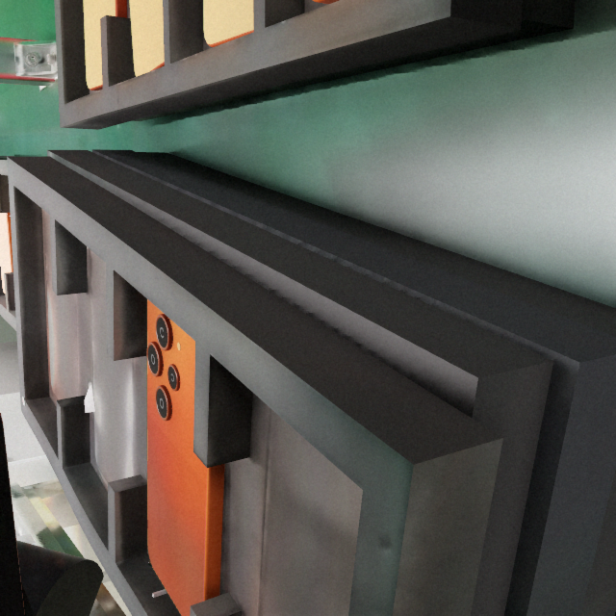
camera to the spot at 455,137 distance pls
a: 82 cm
b: 127 cm
c: 35 cm
d: 54 cm
Answer: c
Calculate the distance from the spot at 523,87 to the spot at 526,286.
a: 3 cm
b: 6 cm
c: 4 cm
d: 9 cm
Answer: d
quick q: the spot at 526,286 under 20 cm from the cam?
a: No
b: Yes
Answer: a
Depth to the spot at 1,148, please.
a: 261 cm
b: 124 cm
Answer: b
please estimate depth for the spot at 94,597
a: 104 cm
b: 53 cm
Answer: b
